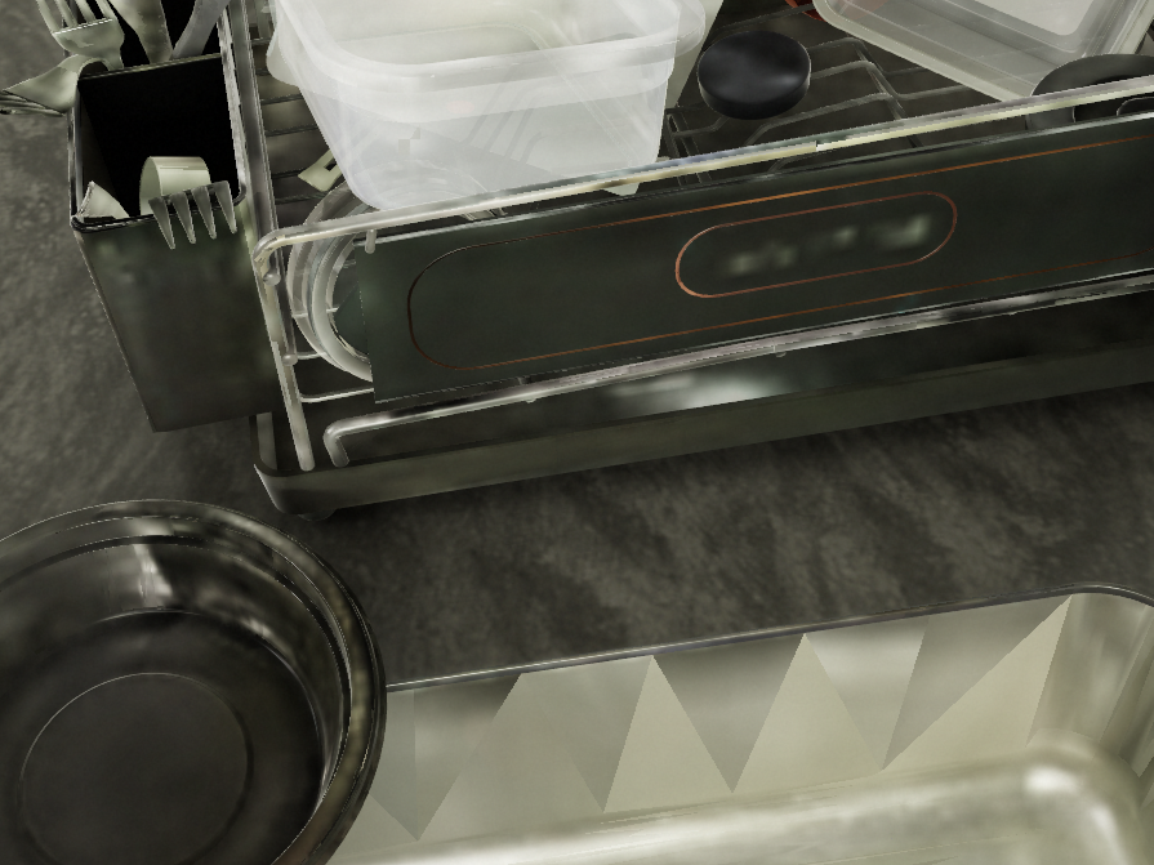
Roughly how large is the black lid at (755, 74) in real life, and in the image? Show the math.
Actual size ≈ 4.7 cm
Edge pixels: (697, 74), (809, 74)
Size in pixels = 809 - 697 = 112 px
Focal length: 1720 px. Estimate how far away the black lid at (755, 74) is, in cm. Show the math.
Distance = focal length * actual size / size in pixels = 1720 * 4.7 / 112 = 72.2 cm
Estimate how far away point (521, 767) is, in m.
0.690
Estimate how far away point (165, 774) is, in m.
0.612
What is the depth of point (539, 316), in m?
0.617
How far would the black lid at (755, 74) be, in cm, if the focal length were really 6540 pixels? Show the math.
Distance = focal length * actual size / size in pixels = 6540 * 4.7 / 112 = 274.4 cm
